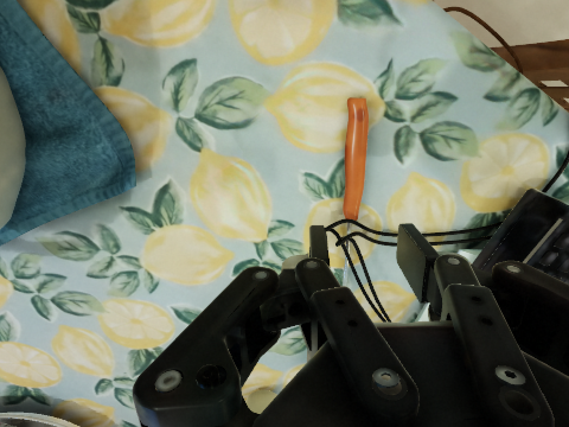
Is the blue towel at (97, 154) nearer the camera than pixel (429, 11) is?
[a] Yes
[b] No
[b] No
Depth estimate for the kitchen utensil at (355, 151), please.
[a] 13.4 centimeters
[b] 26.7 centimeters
[b] 26.7 centimeters
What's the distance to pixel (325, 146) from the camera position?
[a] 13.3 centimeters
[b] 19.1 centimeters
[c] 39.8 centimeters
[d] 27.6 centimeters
[d] 27.6 centimeters
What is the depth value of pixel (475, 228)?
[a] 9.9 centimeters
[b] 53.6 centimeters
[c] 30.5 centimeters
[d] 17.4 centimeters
[c] 30.5 centimeters
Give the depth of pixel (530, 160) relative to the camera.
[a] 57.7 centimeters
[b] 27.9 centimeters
[b] 27.9 centimeters
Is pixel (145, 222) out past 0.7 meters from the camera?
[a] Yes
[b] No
[b] No
